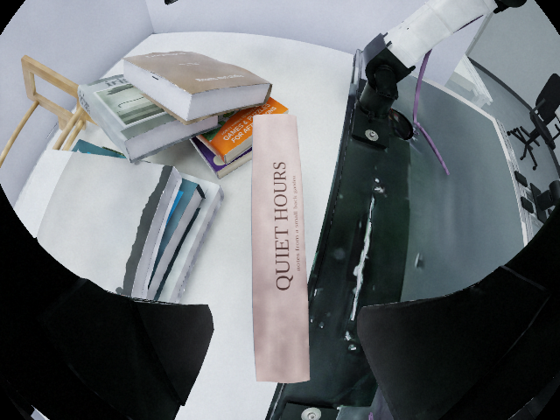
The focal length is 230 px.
**Question:** How far is the brown book at <213, 80> from me, looking through this camera? [cm] A rough figure will do.
**Answer:** 24 centimeters, roughly.

**Question:** How far are the grey book at <115, 101> and the brown book at <213, 80> from each other? [cm] A rough figure will do.
**Answer:** Looks like 14 centimeters.

**Question:** how far away is the grey book at <115, 101> from the camera in this shot
[cm] A rough figure will do.
**Answer:** Its depth is about 22 centimeters.

**Question:** The pink book at <282, 159> is how far from the camera? [cm] A rough figure will do.
**Answer:** About 18 centimeters.

